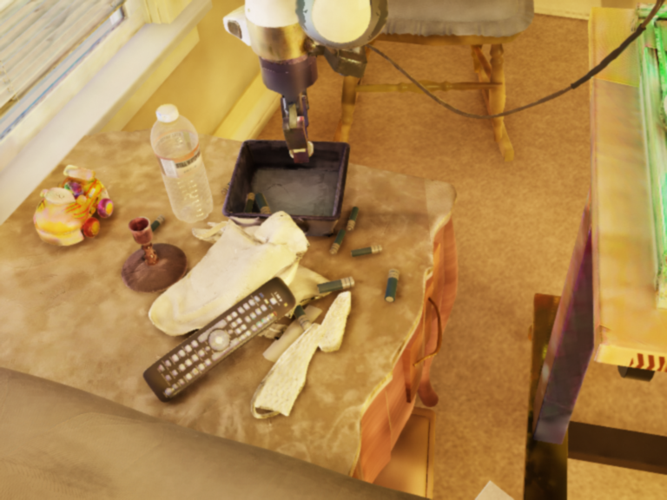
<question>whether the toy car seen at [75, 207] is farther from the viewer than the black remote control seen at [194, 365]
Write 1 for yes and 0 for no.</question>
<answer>1</answer>
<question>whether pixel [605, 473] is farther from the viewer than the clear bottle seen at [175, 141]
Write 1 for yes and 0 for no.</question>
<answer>1</answer>
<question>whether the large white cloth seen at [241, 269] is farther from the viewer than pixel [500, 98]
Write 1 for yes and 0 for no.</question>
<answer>0</answer>
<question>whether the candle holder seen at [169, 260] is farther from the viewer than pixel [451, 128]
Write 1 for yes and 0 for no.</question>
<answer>0</answer>
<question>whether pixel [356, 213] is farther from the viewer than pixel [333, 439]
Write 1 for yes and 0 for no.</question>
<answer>1</answer>
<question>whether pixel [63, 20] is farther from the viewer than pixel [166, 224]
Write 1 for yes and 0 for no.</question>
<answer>1</answer>
